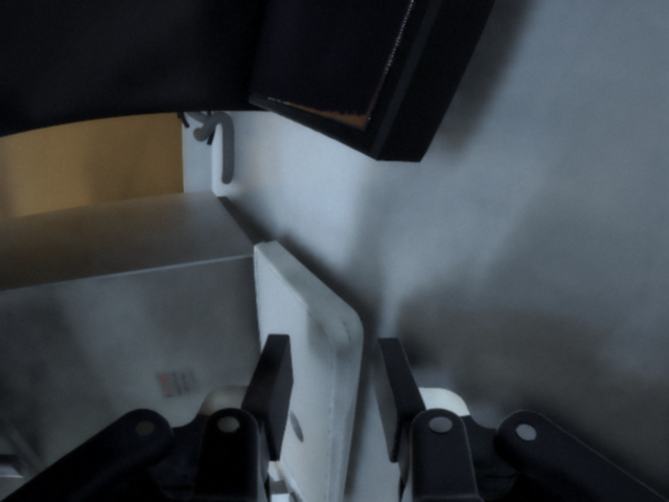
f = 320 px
Q1. Straight-line distance, pixel <529, 371> to pixel <39, 413>? Use m. No need to be exact. Leave out the unit.
A1. 0.28

Q2. Pixel <164, 319> is how far from the camera? Use m. No need to be exact. Leave out the unit.
A2. 0.16

Q3. Of the two, pixel <327, 370> and pixel <39, 413>, which is closest to the camera?
A3. pixel <327, 370>

Q4. Who is nearer to the camera, pixel <446, 237> or pixel <529, 371>?
A4. pixel <529, 371>

Q5. the depth at pixel <395, 132>? Use m. No need to be exact. Leave out the unit.
A5. 0.03

Q6. Tell me how far into the scene pixel <16, 361> sits, measured from the camera. Use m. No need to be exact. Leave out the unit.
A6. 0.12

Q7. Measure the straight-line distance from pixel <327, 370> to pixel <16, 361>. Use m. No need to be exact. Leave out the unit.
A7. 0.20

